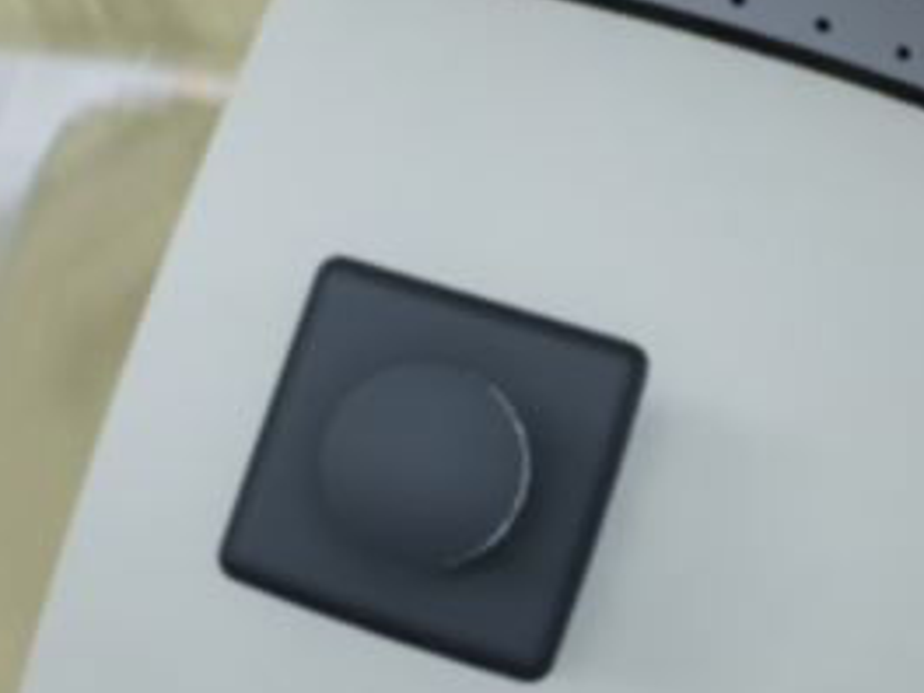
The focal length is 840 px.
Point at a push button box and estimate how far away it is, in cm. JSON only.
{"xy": [435, 456], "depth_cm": 14.8}
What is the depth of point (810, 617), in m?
0.205
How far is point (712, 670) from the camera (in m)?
0.206
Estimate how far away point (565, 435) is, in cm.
17.3
